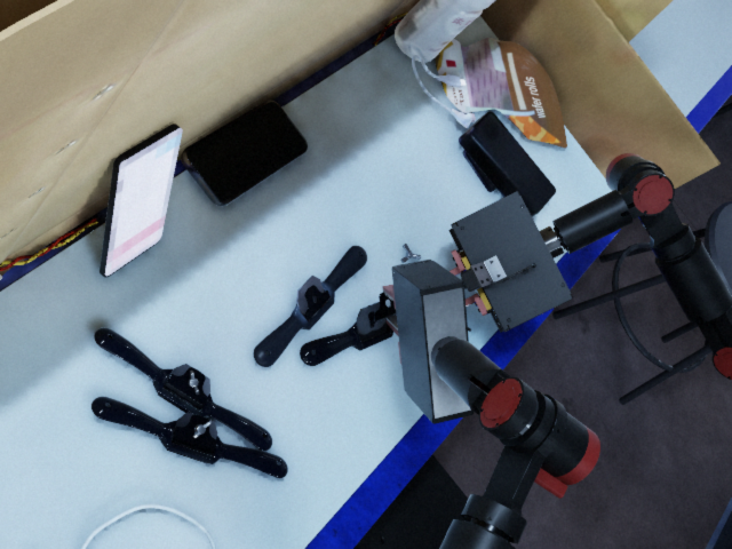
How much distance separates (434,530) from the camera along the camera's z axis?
161.2 centimetres

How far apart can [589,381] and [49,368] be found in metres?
1.689

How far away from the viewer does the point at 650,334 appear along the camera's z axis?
2.557 meters

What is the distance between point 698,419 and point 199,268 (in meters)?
1.864

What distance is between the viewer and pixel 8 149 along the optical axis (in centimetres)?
59.4

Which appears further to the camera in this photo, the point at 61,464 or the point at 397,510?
the point at 397,510

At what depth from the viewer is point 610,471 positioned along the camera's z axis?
90.62 inches

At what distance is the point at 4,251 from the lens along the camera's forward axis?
0.863 metres

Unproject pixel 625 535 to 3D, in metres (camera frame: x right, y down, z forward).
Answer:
(0.594, 0.600, 2.255)

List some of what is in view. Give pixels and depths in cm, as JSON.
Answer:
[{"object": "black phone", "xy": [227, 149], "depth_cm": 109.7}, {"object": "black spokeshave", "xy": [182, 384], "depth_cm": 96.4}, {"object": "standing phone", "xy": [143, 165], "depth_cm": 88.0}, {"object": "black box", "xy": [519, 175], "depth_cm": 131.4}]

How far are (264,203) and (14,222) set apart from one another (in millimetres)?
366

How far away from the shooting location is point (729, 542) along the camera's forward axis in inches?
36.82

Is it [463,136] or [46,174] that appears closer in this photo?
[46,174]

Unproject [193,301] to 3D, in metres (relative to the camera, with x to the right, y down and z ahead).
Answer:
(-0.179, 0.028, 1.020)

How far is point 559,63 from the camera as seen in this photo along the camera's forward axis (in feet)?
4.634

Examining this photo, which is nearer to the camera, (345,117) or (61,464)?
(61,464)

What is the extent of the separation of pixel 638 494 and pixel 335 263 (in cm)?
147.0

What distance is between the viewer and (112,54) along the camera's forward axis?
575 millimetres
